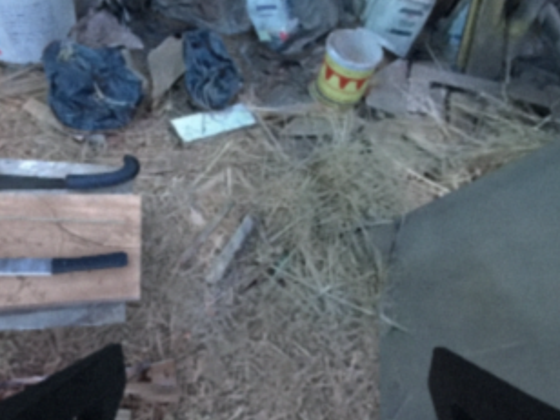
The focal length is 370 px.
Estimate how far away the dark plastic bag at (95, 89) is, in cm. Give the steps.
Physical size ≈ 19.7 cm
Edge pixels: (95, 49), (95, 130)
Apparent size = 130 - 49 = 81 px
Depth = focal length * physical size / apparent size = 370 * 19.7 / 81 = 90.0 cm
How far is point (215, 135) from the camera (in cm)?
105.0
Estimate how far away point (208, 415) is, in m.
0.74
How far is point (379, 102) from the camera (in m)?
1.20
